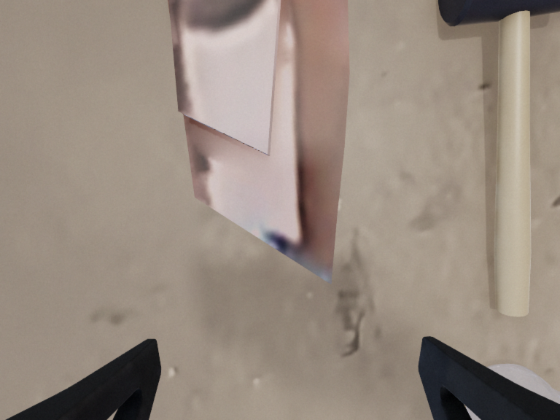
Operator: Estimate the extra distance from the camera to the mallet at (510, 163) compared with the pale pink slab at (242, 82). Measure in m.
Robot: 0.127 metres
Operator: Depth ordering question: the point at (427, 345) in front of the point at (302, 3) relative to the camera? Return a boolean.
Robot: true
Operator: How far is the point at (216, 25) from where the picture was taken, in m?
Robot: 0.128 metres
